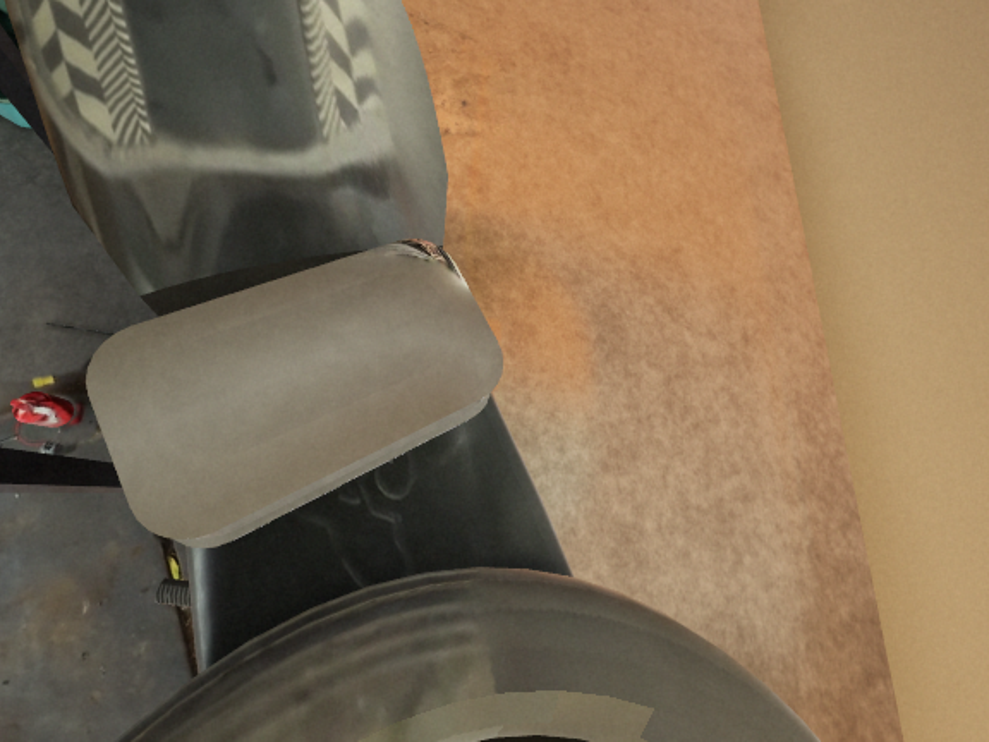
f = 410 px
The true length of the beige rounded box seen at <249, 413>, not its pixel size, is 7.2 inches.
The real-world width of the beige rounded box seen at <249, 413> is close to 4.6 inches.
